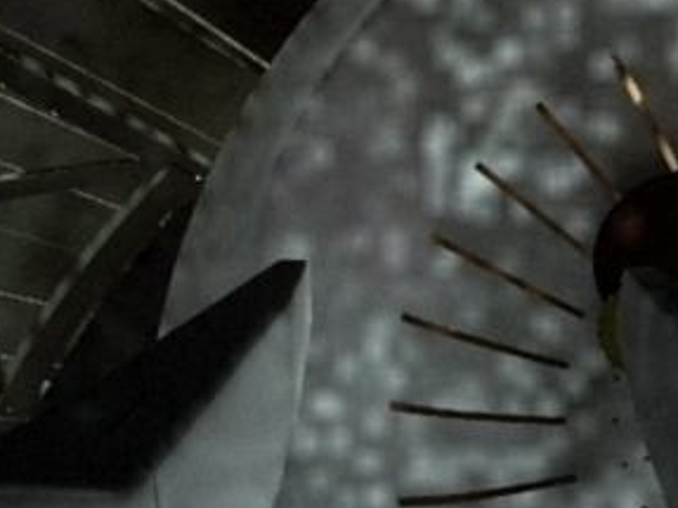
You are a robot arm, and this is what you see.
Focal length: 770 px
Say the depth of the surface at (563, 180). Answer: I'd say 26.6 cm.
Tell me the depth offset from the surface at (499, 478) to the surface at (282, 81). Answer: Something like -6.0 cm.
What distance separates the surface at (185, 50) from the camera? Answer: I'd say 121.8 cm.
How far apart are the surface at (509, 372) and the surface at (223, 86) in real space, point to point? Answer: It comes to 109.2 cm.
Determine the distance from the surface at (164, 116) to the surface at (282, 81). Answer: Best guess: 105.4 cm.
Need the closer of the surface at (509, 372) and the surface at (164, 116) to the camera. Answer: It looks like the surface at (509, 372) is nearer.
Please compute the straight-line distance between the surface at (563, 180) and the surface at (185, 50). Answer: They're about 104.5 cm apart.
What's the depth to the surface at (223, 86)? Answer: 128.9 cm.
